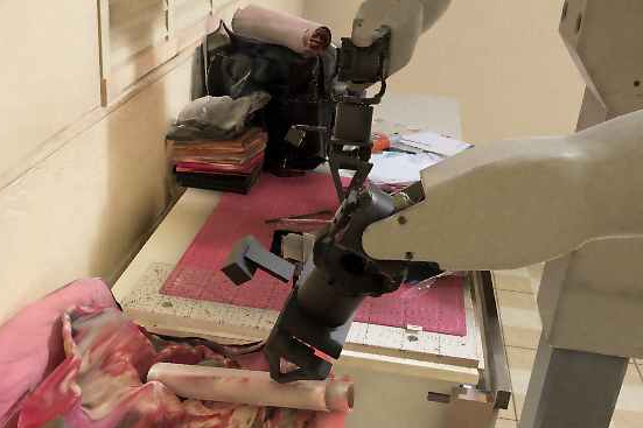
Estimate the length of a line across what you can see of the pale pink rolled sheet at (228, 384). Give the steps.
True size ≈ 24.7 cm
Endpoints: (147, 377), (354, 396)
Size in the image = √((354 − 147)² + (396 − 377)²) = 208 px
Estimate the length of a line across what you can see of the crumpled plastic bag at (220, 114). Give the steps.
True size ≈ 7.8 cm
Endpoints: (219, 96), (223, 134)
Size in the image = √((223 − 219)² + (134 − 96)²) = 38 px
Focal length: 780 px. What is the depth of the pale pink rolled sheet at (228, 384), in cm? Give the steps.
Distance = focal length × true size ÷ size in the image = 780 × 24.7 ÷ 208 = 92.6 cm
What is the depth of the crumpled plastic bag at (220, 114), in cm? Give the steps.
Distance = focal length × true size ÷ size in the image = 780 × 7.8 ÷ 38 = 160.1 cm
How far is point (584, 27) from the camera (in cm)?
104.7
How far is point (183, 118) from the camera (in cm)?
152.3
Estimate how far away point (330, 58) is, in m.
1.635
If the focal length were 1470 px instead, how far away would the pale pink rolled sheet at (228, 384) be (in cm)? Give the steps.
Distance = focal length × true size ÷ size in the image = 1470 × 24.7 ÷ 208 = 174.6 cm
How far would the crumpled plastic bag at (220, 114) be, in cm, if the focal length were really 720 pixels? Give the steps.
Distance = focal length × true size ÷ size in the image = 720 × 7.8 ÷ 38 = 147.8 cm
